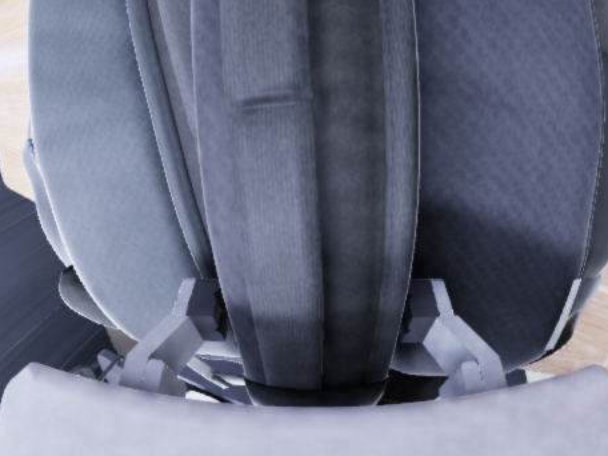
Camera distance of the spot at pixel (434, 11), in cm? 8.0
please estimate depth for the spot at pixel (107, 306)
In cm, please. 15.6
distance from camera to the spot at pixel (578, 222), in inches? 3.5
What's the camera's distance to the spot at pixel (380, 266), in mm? 89
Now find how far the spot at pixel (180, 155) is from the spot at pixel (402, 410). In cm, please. 10.7
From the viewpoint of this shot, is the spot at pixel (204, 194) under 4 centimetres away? no
